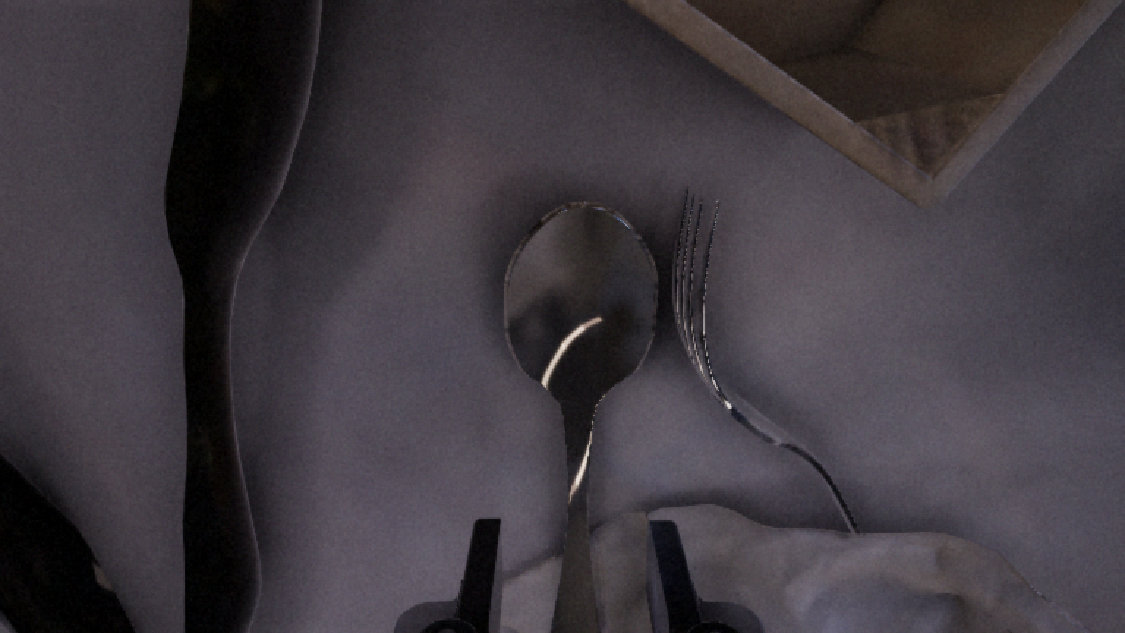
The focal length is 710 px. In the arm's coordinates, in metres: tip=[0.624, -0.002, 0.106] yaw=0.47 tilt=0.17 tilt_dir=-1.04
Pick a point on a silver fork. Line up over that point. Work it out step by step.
Silver fork: at (740, 409)
Spot straight below the gripper: (574, 494)
Error right in the image: about 0.042 m
Error up in the image: about 0.030 m
Image right, in the arm's axes = (cos(yaw), sin(yaw)) = (cos(0.47), sin(0.47)) = (0.892, 0.453)
Image up, in the arm's axes = (-sin(yaw), cos(yaw)) = (-0.453, 0.892)
Move = error right * image right + error up * image up = 0.042 * (0.892, 0.453) + 0.030 * (-0.453, 0.892) = (0.024, 0.046) m
Goal = tip + move = (0.624, -0.002) + (0.024, 0.046) = (0.648, 0.044) m
Length of the move = sqrt(0.024^2 + 0.046^2) = 0.052 m
Lined up already (within 0.02 m)? 0.052 >= 0.02, so no
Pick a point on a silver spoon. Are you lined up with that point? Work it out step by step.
Silver spoon: at (572, 287)
Spot straight below the gripper: (574, 494)
Error right in the image: about -0.001 m
Error up in the image: about 0.061 m
Image right, in the arm's axes = (cos(yaw), sin(yaw)) = (cos(0.47), sin(0.47)) = (0.892, 0.453)
Image up, in the arm's axes = (-sin(yaw), cos(yaw)) = (-0.453, 0.892)
Move = error right * image right + error up * image up = -0.001 * (0.892, 0.453) + 0.061 * (-0.453, 0.892) = (-0.029, 0.054) m
Goal = tip + move = (0.624, -0.002) + (-0.029, 0.054) = (0.595, 0.052) m
Length of the move = sqrt((-0.029)^2 + 0.054^2) = 0.061 m
Lined up (within 0.02 m)? 0.061 >= 0.02, so no
